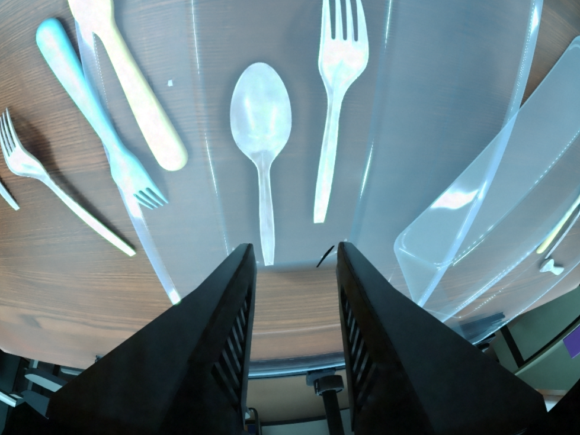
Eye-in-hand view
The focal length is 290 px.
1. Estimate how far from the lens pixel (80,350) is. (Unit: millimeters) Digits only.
372
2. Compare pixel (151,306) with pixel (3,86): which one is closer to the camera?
pixel (3,86)
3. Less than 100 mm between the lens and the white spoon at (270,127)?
Nope
